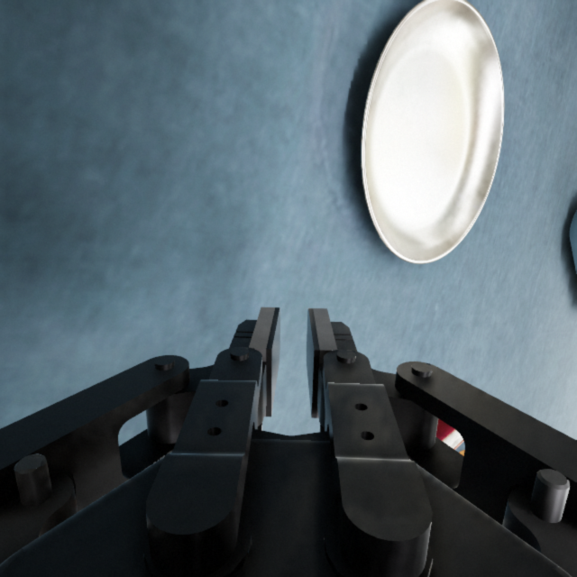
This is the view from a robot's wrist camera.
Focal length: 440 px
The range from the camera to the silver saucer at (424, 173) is twenty-seven centimetres.
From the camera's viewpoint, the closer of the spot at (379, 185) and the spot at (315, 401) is the spot at (315, 401).
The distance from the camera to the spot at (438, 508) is seven centimetres.
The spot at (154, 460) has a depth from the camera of eleven centimetres.
